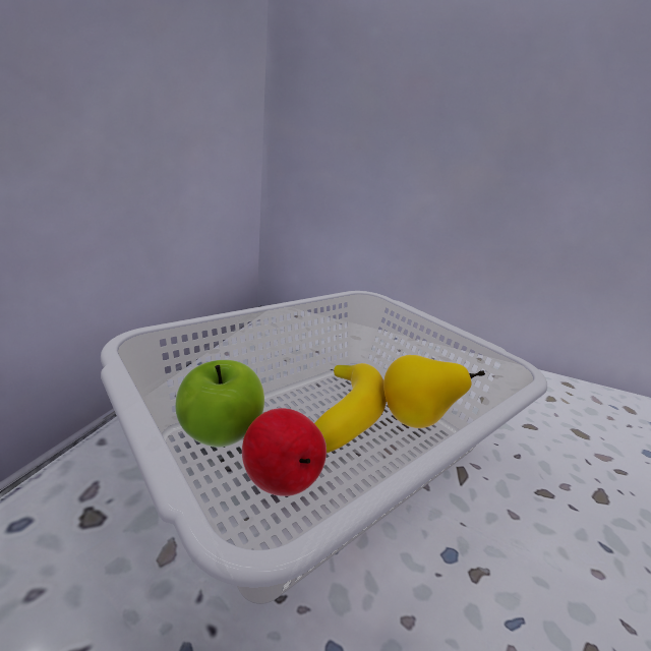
Distance of the spot at pixel <560, 367> from the lens?
approx. 581mm
how much further is the yellow banana at <365, 412> than the red apple at <283, 439> from the cam
approx. 90mm
Which sits closer to the camera, the green apple at <204, 412> or the yellow pear at <419, 404>, in this frame?
the green apple
When you look at this picture and think about how far things are from the camera, which would you say is nearer, the spot at pixel <462, 640> or the white plastic basket at <140, 377>?
the spot at pixel <462, 640>
distance from camera to the spot at pixel <324, 137>?
approx. 583mm
Please report how much more distance separates the camera from the spot at pixel <81, 77> than from the spot at pixel <13, 544>.
approx. 67mm
Where along the depth axis is the spot at pixel <648, 50>, counting from the camera?
approx. 421mm
Report the depth value at the spot at pixel <128, 287>.
approx. 424mm
